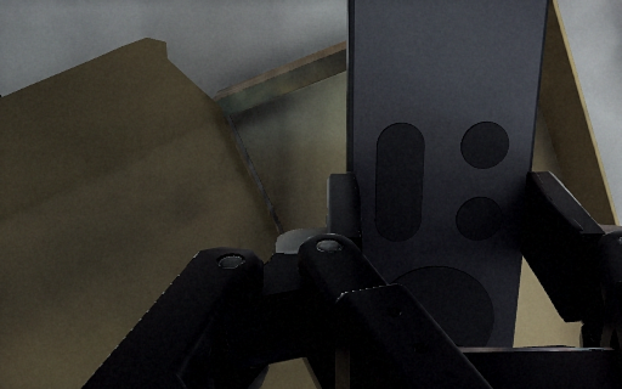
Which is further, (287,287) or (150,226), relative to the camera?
(150,226)

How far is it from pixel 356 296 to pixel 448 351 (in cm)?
1.8

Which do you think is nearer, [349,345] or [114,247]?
[349,345]

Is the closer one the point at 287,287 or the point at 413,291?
the point at 287,287

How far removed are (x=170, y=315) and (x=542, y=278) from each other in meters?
0.094

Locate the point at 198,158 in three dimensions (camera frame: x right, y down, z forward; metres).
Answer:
(-0.039, -0.012, 0.227)

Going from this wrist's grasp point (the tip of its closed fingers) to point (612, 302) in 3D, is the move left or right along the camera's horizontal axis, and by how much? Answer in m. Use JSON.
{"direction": "right", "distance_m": 0.017}

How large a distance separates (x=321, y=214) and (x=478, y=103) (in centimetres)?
13.1

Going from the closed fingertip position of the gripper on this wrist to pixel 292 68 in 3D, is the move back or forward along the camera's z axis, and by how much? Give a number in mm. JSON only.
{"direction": "forward", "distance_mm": 54}

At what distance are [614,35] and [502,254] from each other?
13.0 cm

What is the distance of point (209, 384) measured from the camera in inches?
4.27

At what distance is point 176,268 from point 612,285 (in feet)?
0.511

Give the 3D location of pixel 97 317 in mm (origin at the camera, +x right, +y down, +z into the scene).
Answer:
(-74, 43, 230)

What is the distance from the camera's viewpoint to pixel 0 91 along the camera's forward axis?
27.3 cm

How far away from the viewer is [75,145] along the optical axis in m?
0.210

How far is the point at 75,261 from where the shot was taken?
22.4 cm

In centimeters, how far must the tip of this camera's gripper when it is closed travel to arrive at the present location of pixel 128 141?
10.4

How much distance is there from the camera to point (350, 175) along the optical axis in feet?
0.536

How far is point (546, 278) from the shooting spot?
0.156 m

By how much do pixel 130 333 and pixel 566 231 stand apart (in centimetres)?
9.3

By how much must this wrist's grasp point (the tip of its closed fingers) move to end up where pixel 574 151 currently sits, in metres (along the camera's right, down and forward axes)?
(0.067, -0.018, 0.074)

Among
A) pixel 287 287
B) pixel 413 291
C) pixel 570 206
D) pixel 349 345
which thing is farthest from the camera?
pixel 413 291

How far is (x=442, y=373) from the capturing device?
0.087 meters

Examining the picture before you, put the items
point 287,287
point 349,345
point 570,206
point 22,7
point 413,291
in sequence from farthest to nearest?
1. point 22,7
2. point 413,291
3. point 570,206
4. point 287,287
5. point 349,345

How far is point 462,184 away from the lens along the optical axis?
16.8 centimetres

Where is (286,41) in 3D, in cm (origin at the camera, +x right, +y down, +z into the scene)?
(-1.0, -6.0, 26.1)

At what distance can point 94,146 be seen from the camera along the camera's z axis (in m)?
0.213
